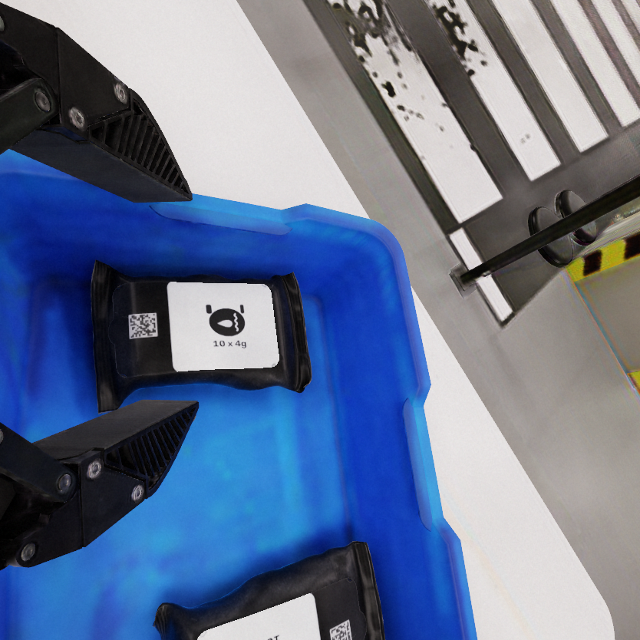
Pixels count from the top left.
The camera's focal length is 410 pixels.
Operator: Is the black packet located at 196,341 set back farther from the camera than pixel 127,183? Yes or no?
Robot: yes
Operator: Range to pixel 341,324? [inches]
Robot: 12.1 in
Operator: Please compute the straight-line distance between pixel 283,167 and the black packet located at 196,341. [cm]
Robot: 18.9 cm
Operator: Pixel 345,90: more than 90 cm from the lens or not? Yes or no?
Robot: yes
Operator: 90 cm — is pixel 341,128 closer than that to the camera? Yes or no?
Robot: no
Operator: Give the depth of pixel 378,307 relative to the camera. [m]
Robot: 0.281 m
